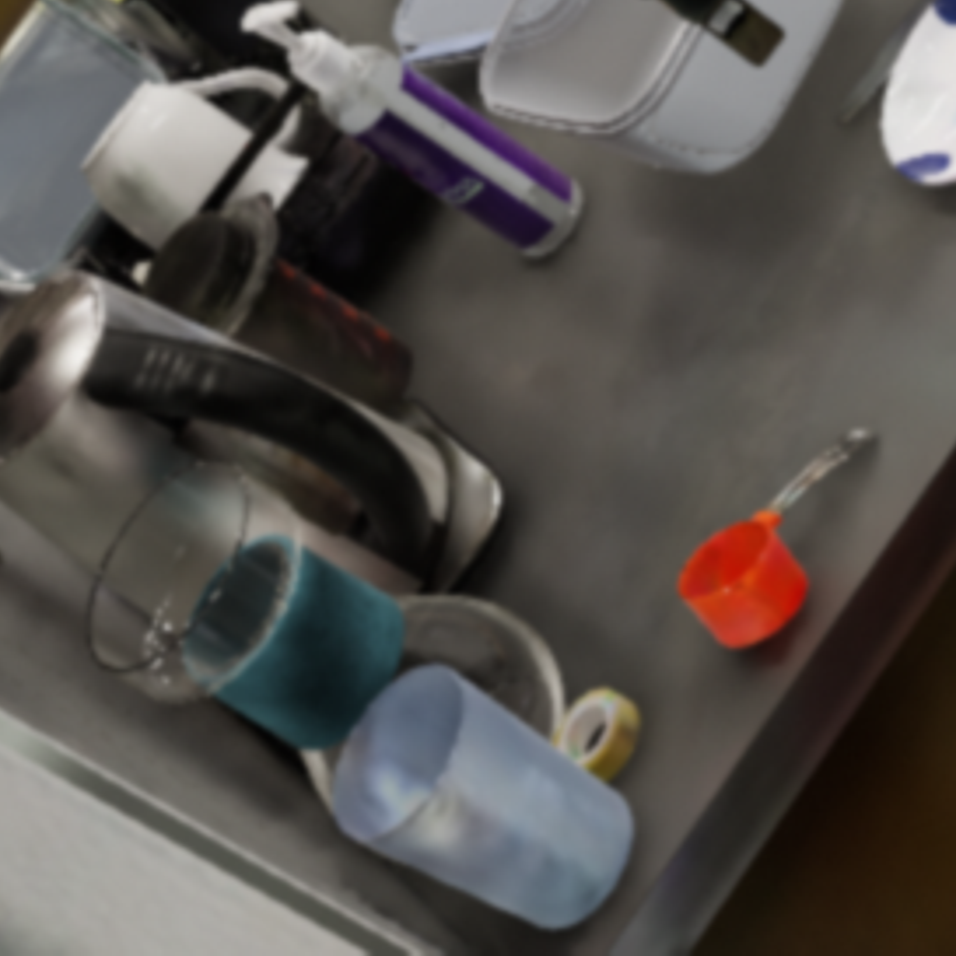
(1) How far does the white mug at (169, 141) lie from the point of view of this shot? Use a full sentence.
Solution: The picture puts the white mug at (169, 141) at a depth of 2.95 m.
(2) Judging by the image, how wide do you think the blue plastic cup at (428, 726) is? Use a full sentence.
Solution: Measured across, the blue plastic cup at (428, 726) comes to 0.08 m.
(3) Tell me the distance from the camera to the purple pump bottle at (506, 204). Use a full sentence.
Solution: From where the picture was taken, the purple pump bottle at (506, 204) is about 2.88 m away.
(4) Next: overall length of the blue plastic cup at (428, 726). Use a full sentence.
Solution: The longest measurement of the blue plastic cup at (428, 726) is around 0.14 m.
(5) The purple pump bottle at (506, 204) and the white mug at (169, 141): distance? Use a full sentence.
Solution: In the real scene, the purple pump bottle at (506, 204) and the white mug at (169, 141) are separated by 0.20 m, point to point.
